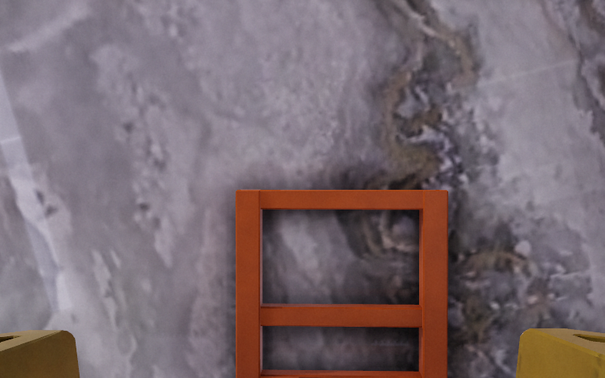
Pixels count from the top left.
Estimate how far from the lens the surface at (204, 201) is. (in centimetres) Seen from the camera, the surface at (204, 201) lies at a depth of 11.8 centimetres.
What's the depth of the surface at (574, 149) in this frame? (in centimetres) Along the camera's viewing axis, the surface at (574, 149) is 11.5 centimetres out.
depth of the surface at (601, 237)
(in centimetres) The range from the camera to the surface at (601, 237) is 11.6 centimetres.
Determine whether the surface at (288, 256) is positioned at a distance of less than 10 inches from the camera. Yep
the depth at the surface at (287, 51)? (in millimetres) In this image, the depth of the surface at (287, 51) is roughly 114 millimetres.
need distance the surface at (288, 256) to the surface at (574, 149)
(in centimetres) The direct distance between the surface at (288, 256) and the surface at (574, 149) works out to 6.4 centimetres.
